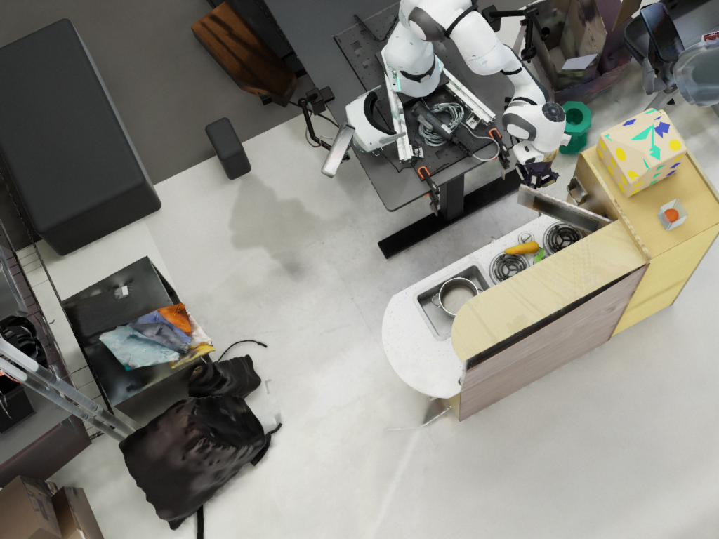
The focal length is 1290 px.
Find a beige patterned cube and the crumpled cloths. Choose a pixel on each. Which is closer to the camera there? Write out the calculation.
Beige patterned cube: at (640, 156), depth ≈ 367.0 cm
Crumpled cloths: at (153, 340), depth ≈ 427.5 cm
Depths: 367.0 < 427.5
Answer: beige patterned cube
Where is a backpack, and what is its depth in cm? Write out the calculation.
Pixel: (194, 457)
Opposite edges: (151, 503), (231, 395)
Size in pixels = √((231 − 151)² + (503 − 395)²) = 134 px
True size ≈ 46.5 cm
Depth = focal length × true size / size in pixels = 1290 × 46.5 / 134 = 447.6 cm
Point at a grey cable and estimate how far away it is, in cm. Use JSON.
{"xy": [435, 107], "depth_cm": 421.8}
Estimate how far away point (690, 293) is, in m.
4.750
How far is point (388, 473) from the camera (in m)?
4.637
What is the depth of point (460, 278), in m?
4.239
